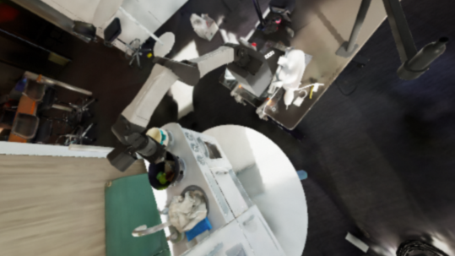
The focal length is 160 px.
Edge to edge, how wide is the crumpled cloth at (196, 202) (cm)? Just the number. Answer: 15.8
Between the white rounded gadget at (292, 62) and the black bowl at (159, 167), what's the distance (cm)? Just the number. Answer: 84.1
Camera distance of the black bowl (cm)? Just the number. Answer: 78.3
